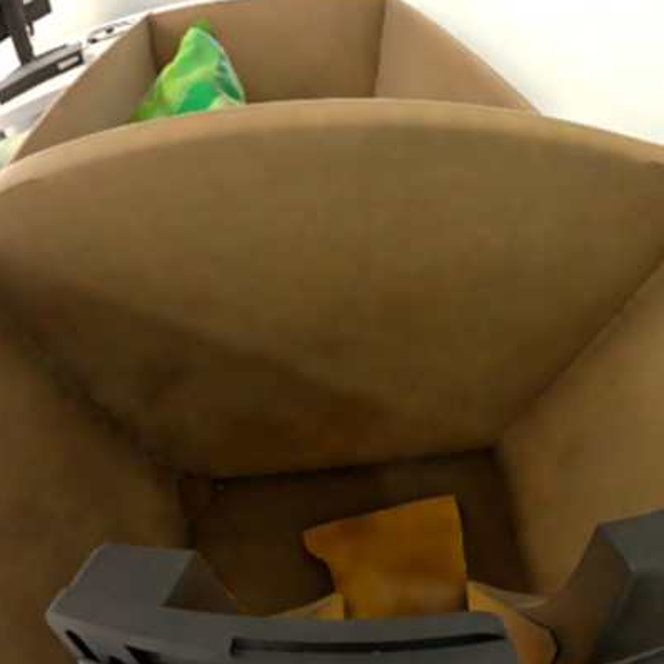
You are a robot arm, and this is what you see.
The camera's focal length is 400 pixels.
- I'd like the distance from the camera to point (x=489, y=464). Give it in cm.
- 18.8 centimetres
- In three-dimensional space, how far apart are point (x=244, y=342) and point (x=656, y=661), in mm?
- 98 millimetres
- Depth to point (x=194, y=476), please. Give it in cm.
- 18.8 centimetres
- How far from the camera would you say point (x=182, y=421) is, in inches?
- 5.0 inches
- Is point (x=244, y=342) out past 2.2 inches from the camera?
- Yes
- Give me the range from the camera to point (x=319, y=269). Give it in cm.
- 7.8 centimetres
